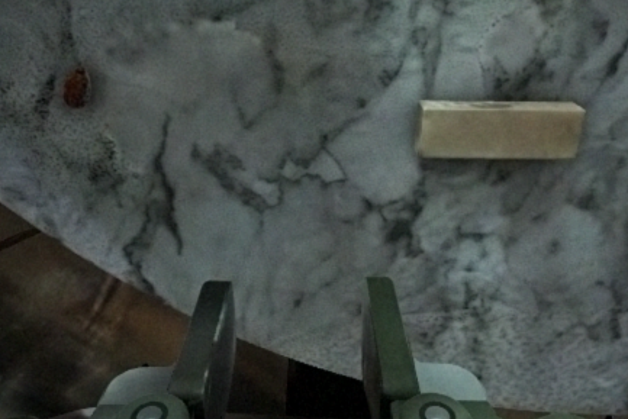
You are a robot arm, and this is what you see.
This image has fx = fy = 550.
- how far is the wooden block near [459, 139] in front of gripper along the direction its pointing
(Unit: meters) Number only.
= 0.136
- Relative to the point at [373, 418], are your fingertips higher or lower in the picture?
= higher
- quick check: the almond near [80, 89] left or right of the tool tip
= left
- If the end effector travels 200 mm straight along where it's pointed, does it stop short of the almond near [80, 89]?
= no
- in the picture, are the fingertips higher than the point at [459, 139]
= no
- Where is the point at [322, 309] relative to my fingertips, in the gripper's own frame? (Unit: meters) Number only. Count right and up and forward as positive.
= 0.009, -0.114, 0.150
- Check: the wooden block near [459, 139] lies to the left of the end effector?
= no
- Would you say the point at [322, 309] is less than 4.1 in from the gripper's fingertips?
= no
